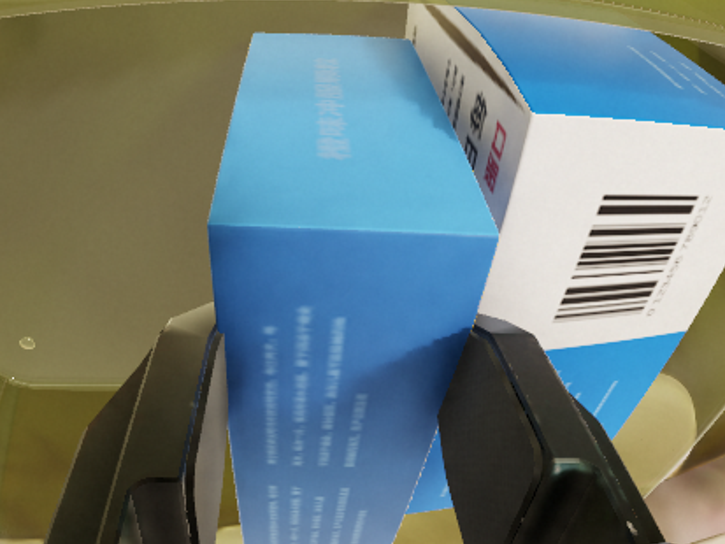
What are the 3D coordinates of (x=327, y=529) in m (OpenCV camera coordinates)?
(-0.007, 0.061, 0.130)

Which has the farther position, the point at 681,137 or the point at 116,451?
the point at 681,137

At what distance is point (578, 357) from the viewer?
12.2cm

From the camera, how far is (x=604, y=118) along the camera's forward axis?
8.2 centimetres

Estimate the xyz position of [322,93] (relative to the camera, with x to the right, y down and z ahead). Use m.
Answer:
(-0.007, -0.032, 0.103)

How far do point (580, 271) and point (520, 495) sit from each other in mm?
52

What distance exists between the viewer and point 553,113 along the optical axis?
0.08 metres

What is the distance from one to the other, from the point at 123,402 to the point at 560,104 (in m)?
0.07

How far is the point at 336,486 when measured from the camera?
0.379 feet

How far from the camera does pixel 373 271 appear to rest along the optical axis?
3.05 inches

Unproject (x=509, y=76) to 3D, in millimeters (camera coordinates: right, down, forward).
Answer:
(23, -30, 85)

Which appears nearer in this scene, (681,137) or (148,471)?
(148,471)

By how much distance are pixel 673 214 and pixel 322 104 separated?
67 mm

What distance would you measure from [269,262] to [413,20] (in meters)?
0.08

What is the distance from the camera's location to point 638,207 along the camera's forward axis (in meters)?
0.10

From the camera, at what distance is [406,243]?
0.246 ft

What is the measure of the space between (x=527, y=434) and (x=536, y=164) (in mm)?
41

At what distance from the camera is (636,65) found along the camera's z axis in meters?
0.10

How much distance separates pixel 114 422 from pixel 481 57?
80 mm

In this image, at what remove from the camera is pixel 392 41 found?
0.427 feet
